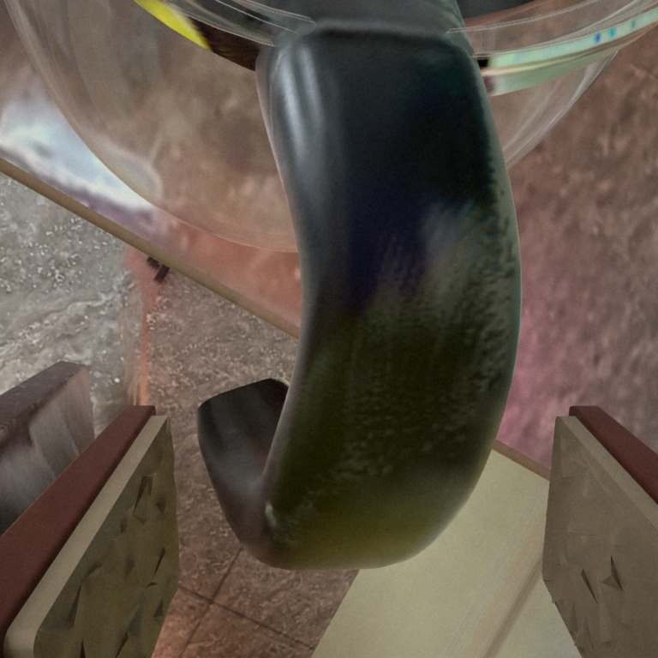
> depth from camera for the point at (10, 135)
0.177 meters
> How much farther from the camera is the point at (119, 296) than the point at (396, 345)?
0.901 meters
> So how far away from us is the point at (132, 543) in this picture?
0.065 meters
> Range to the point at (624, 561)?
0.062 meters
> If I'm looking through this camera, how far away is the point at (92, 463)?
0.066 meters
